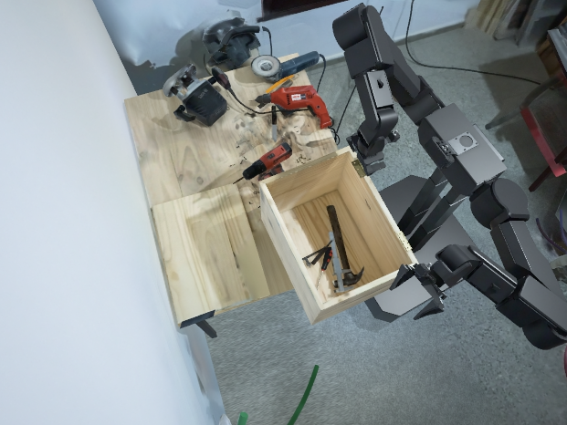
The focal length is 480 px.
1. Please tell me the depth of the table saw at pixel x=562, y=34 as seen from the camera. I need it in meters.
around 2.15m
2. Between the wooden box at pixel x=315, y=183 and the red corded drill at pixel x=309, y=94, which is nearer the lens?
the wooden box
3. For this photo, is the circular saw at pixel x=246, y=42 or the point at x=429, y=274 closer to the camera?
the point at x=429, y=274
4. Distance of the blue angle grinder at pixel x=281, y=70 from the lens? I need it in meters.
around 2.03m
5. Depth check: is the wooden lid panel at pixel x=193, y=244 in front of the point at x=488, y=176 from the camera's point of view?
no
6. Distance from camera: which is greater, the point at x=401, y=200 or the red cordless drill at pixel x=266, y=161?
the point at x=401, y=200
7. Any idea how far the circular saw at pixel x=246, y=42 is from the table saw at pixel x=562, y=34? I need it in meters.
around 1.45m
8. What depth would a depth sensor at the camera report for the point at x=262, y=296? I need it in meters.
around 1.72m
